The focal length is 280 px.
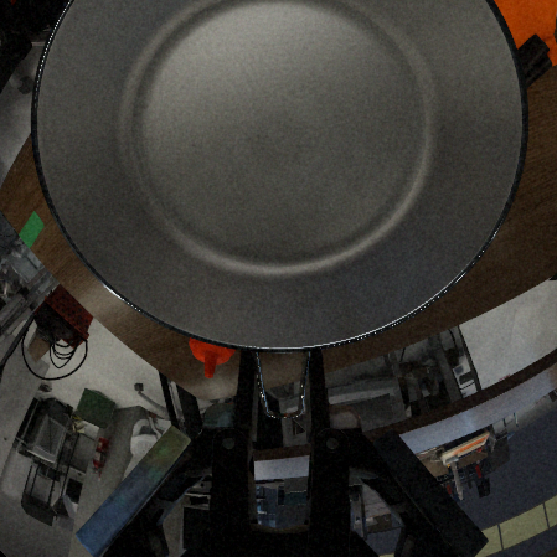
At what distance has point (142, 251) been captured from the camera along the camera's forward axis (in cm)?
8.5

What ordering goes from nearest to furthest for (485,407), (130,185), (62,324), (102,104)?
(102,104)
(130,185)
(485,407)
(62,324)

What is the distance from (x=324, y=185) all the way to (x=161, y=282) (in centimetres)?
6.3

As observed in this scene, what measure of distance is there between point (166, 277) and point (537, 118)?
1.049 ft

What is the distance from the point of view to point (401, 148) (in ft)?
0.24

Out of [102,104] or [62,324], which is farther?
[62,324]

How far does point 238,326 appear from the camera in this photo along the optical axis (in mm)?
98

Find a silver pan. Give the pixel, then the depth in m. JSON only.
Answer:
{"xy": [159, 124], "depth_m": 0.069}

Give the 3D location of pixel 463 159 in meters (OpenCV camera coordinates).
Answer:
(0.055, -0.035, 0.063)

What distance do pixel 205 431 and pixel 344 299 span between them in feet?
0.23

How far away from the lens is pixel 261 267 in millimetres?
101

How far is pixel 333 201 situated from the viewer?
0.280 ft

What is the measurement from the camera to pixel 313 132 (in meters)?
0.07

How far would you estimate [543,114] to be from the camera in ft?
0.45

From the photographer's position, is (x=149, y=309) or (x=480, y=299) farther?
(x=480, y=299)

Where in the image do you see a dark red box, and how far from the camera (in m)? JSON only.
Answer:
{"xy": [66, 316], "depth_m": 1.050}

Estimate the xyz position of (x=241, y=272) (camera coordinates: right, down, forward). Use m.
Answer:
(-0.014, -0.002, 0.101)

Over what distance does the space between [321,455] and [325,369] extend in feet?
0.99

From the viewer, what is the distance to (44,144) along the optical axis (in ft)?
0.16
